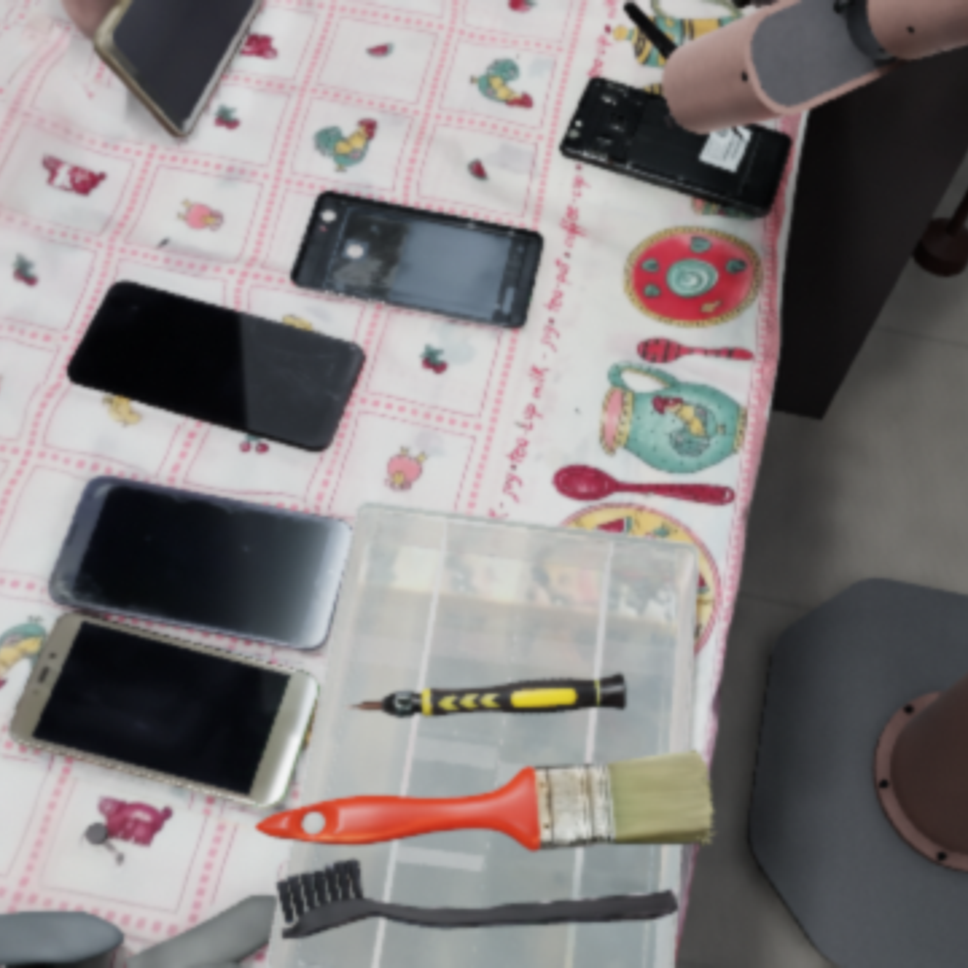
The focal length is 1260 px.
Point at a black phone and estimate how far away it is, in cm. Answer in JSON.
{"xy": [275, 388], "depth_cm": 74.9}
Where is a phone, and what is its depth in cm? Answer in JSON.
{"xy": [286, 574], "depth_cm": 69.8}
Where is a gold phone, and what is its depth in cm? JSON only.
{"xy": [95, 673], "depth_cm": 66.5}
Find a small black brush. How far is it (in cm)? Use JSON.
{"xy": [332, 912], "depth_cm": 56.9}
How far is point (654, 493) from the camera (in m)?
0.743
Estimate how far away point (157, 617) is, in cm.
68.2
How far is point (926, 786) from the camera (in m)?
1.373
